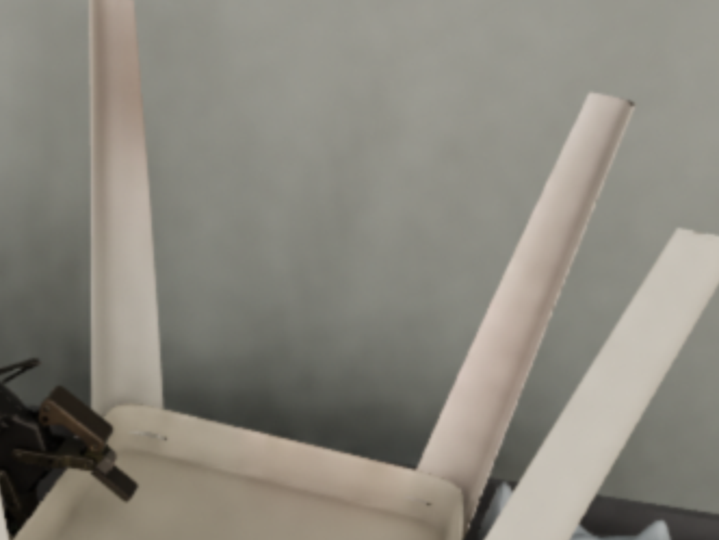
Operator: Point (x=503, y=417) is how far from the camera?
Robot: Approx. 93.1 cm.
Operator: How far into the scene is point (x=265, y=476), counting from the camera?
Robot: Approx. 99.9 cm.
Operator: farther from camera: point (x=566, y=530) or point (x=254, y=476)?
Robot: Point (x=254, y=476).
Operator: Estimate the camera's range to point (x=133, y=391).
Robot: Approx. 99.5 cm.
